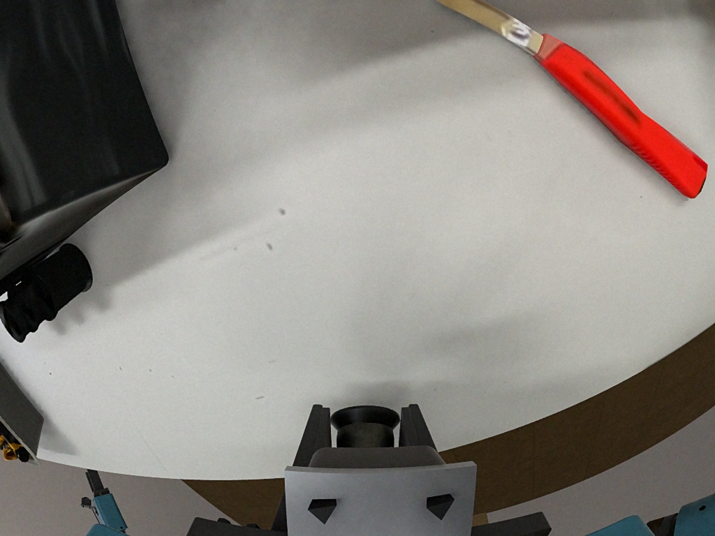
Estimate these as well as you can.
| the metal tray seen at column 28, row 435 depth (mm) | 194 |
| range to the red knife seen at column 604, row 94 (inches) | 3.4 |
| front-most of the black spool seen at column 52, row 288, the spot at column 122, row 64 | spot at column 122, row 64 |
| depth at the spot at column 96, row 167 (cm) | 7.3 |
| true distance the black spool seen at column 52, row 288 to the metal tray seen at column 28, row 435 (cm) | 28.1 |
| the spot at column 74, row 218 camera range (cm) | 9.2 |
